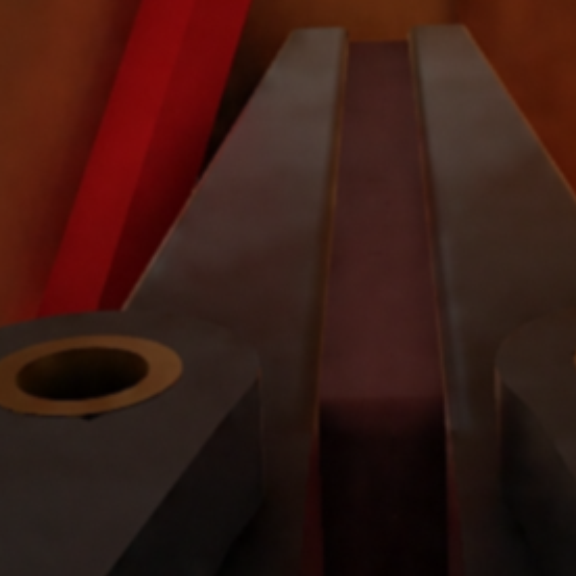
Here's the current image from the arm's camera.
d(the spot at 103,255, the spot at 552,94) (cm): 7.7
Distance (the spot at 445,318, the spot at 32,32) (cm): 4.3
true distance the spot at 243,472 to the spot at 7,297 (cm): 5.4
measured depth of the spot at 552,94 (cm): 16.1
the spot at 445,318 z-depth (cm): 6.4
